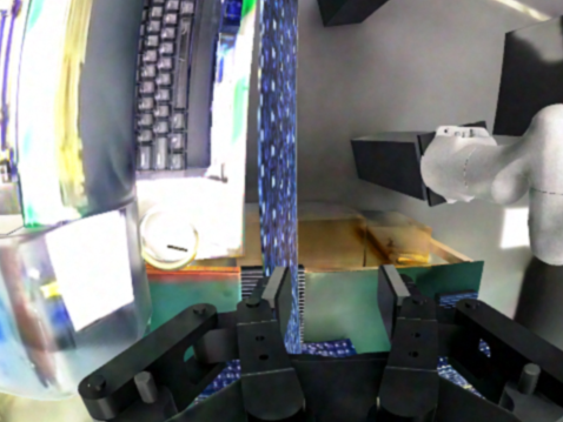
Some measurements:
Relative distance to fingertips: is the white panel at 104,265 or the point at 216,52 closer?
The white panel at 104,265.
What is the two-direction offset between the gripper axis and the blue board at 284,219? Use cm. A rough figure will do.
4 cm to the left, then 1 cm up.
Do I correct left or right to get aligned with the small blue block at 232,0?
Left.
The point at 191,113 — how much sideways and how much up or down to line up? Use cm. A rough figure will do.
17 cm to the left, then 11 cm up.
Along the approach vector, what's the offset from the TCP to the round white cylinder at 163,266? Use cm. A rough figure will do.
Approx. 21 cm.
vertical distance from gripper axis to the small blue block at 232,0 (end-effector frame)? Use cm. A rough figure will do.
24 cm up.
Estimate the distance from the camera to the small blue block at 232,0. Use cm. A rough figure will do.
Approx. 32 cm.
Is the round white cylinder at 163,266 sitting left or right of the fingertips?
Left.
